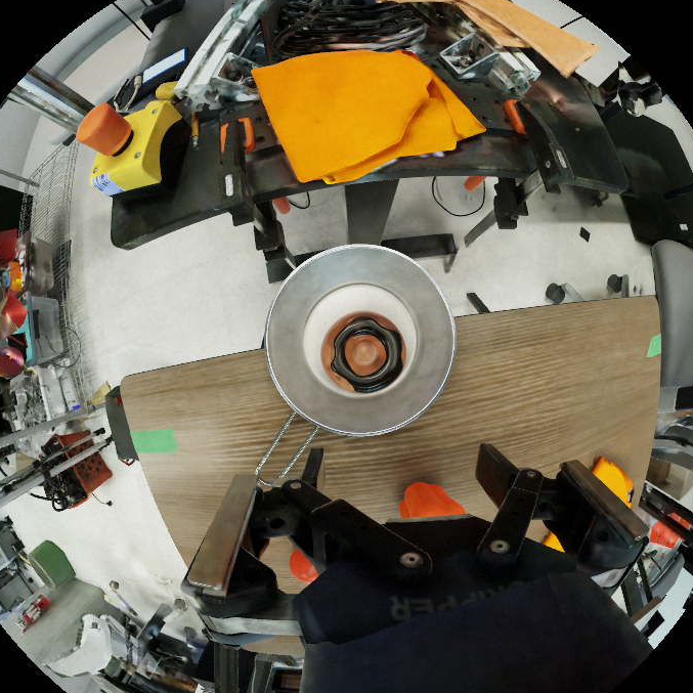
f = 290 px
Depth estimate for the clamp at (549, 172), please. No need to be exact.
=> 18 centimeters
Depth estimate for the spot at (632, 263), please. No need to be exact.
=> 86 centimeters
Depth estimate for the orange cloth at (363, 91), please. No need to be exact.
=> 18 centimeters
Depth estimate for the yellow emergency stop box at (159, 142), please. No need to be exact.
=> 17 centimeters
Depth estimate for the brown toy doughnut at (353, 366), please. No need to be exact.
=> 20 centimeters
